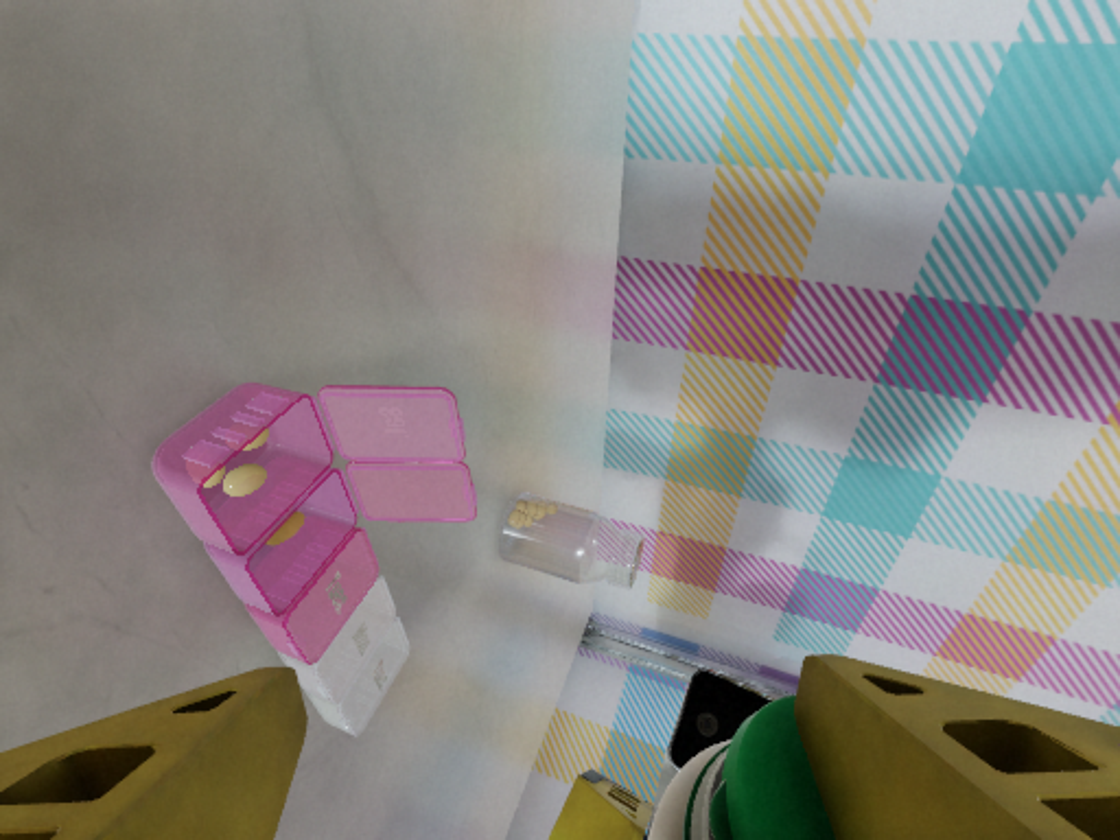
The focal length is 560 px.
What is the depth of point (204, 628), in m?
0.165
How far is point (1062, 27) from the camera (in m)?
0.353
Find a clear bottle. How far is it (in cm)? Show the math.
Position in the image: (534, 528)
Endpoints: (501, 524), (612, 554)
Size in the image = sqrt((612 - 501)^2 + (554 - 524)^2) = 115 px
True size: about 7.7 cm
Distance from the camera = focal length * true size / size in the image = 560 * 7.7 / 115 = 37.5 cm
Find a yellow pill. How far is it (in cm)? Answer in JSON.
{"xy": [248, 480], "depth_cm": 15.5}
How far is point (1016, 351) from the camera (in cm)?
46.3
